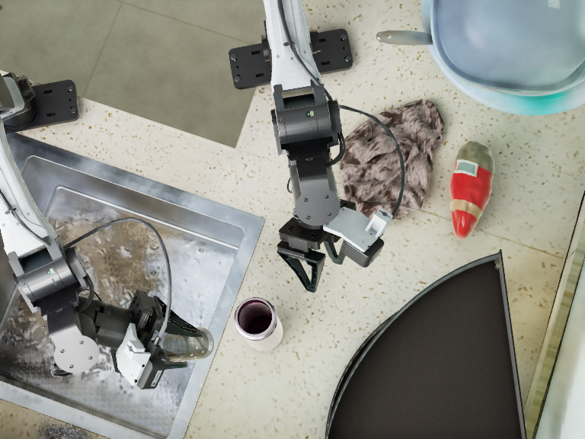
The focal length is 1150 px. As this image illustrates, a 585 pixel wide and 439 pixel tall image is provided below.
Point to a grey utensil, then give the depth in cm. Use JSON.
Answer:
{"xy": [406, 35], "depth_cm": 175.5}

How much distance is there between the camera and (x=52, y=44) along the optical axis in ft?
9.135

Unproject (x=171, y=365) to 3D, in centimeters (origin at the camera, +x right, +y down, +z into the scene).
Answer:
(-16.8, 20.2, 159.8)

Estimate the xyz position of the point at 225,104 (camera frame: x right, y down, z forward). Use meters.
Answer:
(-0.158, -0.273, 2.728)

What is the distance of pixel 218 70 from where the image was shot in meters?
2.747

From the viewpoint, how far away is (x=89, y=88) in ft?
9.037

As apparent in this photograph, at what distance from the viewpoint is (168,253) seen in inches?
80.14

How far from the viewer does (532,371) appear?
1783 mm

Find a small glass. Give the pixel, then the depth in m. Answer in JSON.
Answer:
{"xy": [176, 346], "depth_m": 1.629}

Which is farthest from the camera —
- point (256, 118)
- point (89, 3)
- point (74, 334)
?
point (89, 3)

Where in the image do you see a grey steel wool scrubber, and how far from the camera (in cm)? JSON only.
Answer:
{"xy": [59, 431], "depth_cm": 178.0}

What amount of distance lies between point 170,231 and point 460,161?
551mm

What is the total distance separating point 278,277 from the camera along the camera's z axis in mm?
1836

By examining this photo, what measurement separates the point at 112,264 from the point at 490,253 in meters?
0.667

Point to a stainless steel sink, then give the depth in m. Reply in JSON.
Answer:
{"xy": [41, 163], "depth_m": 1.939}

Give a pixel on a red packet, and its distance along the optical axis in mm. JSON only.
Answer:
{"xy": [468, 209], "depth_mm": 1764}

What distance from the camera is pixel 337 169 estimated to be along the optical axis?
1871mm

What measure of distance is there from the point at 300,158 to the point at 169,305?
0.255 m

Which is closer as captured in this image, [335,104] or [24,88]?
[335,104]

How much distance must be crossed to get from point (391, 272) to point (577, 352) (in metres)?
0.382

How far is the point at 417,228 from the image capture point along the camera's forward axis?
1842 mm

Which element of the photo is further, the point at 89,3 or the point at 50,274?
the point at 89,3
